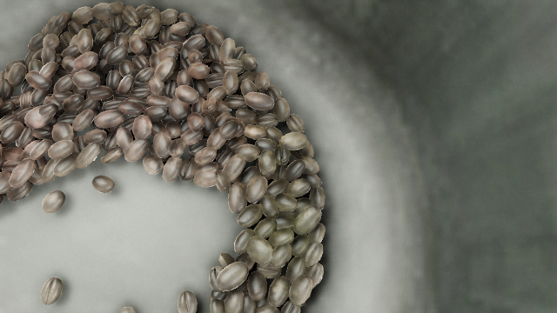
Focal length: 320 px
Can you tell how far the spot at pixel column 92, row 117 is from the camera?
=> Roughly 14.0 centimetres.
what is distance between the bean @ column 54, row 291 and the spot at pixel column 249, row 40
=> roughly 13.5 centimetres
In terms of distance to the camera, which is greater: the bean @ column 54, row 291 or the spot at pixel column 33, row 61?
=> The spot at pixel column 33, row 61 is further away.
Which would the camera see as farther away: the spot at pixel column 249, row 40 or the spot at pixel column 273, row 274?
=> It's the spot at pixel column 249, row 40.
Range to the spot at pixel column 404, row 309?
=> 11.8 centimetres, roughly.
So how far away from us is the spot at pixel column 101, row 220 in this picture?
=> About 13.5 centimetres from the camera.
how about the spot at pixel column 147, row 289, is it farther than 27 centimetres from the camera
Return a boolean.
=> False
